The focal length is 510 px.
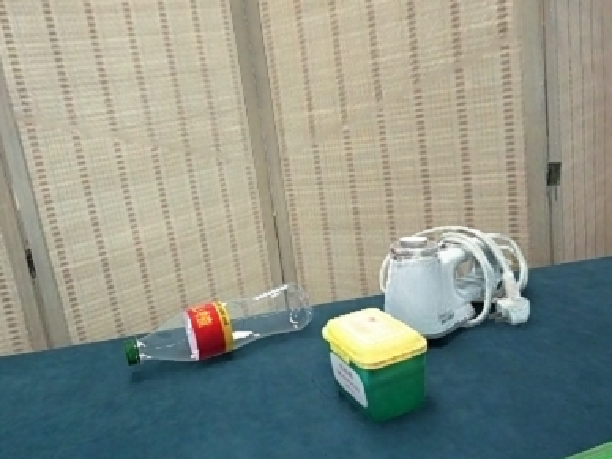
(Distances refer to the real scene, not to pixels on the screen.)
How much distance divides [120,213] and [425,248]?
20.01 inches

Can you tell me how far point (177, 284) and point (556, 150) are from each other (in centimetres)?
66.7

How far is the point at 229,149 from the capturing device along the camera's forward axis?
96.3 cm

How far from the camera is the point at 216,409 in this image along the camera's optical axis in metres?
0.512

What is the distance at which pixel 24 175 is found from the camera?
71.5 centimetres

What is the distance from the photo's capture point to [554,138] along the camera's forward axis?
2.779ft

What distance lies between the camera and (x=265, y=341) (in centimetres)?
64.6

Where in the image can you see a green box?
(373, 388)

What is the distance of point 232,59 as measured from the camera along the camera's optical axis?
947 mm

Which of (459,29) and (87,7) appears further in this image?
(459,29)

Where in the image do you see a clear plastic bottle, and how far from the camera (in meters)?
(292,313), 0.635 meters

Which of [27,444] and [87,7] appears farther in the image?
[87,7]

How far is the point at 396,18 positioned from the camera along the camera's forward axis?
859 mm

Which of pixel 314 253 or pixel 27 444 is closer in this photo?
pixel 27 444

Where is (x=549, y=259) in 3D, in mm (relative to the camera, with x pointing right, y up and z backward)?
(379, -47, -875)

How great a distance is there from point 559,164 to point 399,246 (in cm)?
36.5

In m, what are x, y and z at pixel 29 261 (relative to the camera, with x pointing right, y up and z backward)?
(-0.425, -0.049, -0.723)

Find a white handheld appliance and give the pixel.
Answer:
(428, 287)

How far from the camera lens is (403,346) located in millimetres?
463

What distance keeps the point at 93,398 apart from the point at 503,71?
0.744 m
